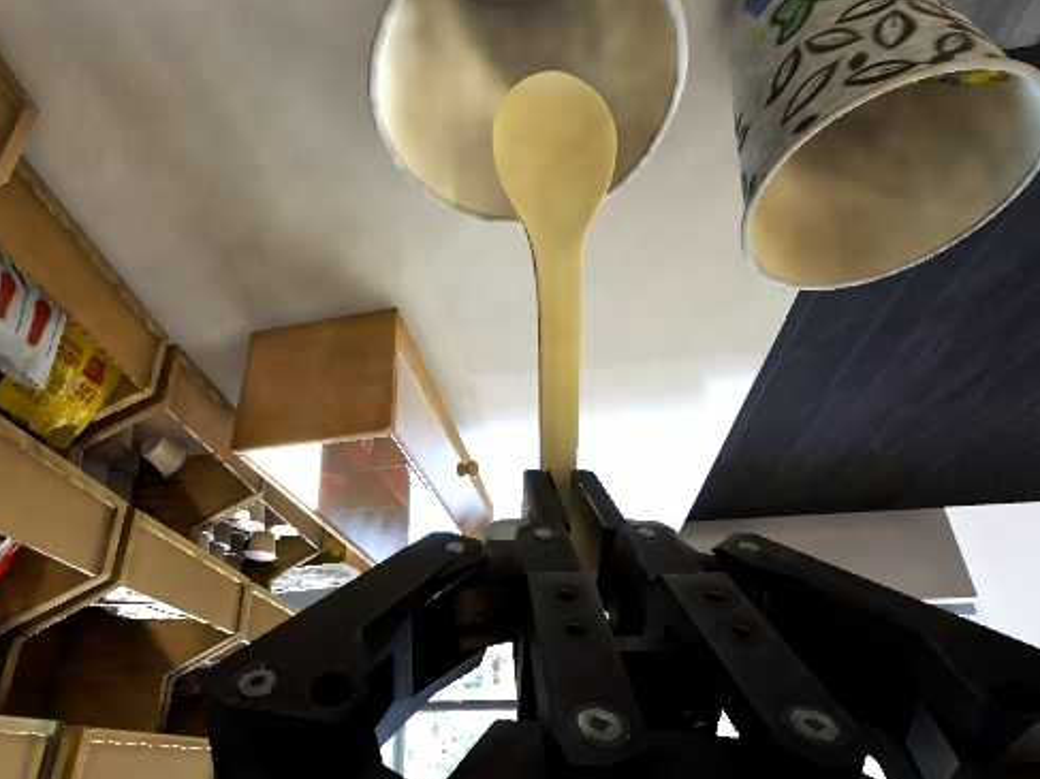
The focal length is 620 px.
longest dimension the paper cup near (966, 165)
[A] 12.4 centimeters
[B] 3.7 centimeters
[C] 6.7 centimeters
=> A
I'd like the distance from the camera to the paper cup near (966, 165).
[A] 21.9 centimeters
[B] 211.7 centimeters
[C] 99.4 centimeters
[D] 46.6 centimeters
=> A
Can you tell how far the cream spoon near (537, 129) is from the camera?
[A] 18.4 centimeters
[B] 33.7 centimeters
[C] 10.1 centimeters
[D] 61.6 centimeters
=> A
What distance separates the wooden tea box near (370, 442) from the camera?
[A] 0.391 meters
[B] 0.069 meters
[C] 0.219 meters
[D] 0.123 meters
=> A
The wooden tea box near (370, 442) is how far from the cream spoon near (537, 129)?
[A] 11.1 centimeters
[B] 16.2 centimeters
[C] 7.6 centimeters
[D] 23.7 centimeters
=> D
